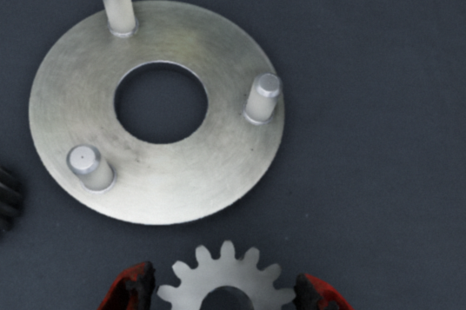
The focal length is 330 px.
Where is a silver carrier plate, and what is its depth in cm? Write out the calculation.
Pixel: (123, 174)
Endpoints: (45, 57), (267, 168)
Apparent span = √((267 - 45)² + (168 - 57)²) = 248 px
Physical span ≈ 13.6 cm
Distance from the camera = focal length × physical span / apparent span = 330 × 13.6 / 248 = 18.1 cm
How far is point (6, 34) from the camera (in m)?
0.19
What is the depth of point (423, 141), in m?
0.19
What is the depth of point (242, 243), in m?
0.17
